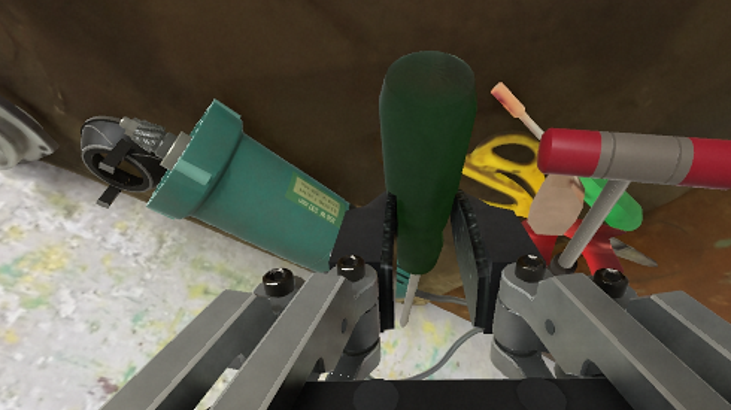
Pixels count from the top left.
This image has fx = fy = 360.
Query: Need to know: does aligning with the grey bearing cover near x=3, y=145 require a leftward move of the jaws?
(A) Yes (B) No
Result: A
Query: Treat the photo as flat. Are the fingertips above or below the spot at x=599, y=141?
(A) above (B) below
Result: B
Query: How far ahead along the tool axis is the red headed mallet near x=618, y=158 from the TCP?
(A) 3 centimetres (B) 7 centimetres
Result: B
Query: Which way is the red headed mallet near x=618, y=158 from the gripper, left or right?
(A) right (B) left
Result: A
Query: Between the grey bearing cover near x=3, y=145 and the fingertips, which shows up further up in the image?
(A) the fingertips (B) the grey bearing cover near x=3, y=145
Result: B
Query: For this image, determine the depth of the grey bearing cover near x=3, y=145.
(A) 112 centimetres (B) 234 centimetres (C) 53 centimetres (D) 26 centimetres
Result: D
